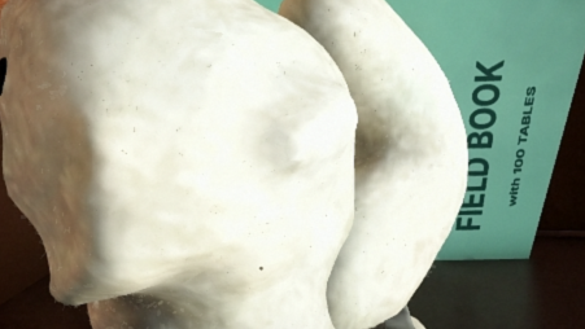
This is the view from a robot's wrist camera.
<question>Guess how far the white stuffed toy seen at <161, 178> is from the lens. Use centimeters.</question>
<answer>Somewhere near 14.0 cm.</answer>
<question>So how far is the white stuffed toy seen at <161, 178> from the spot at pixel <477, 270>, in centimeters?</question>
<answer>32.8 cm</answer>
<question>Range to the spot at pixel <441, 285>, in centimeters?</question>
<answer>It's 42.2 cm away.</answer>
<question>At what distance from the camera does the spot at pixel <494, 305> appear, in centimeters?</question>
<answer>About 40.2 cm.</answer>
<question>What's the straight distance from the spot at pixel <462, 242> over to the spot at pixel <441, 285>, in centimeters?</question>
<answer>Around 3.5 cm.</answer>
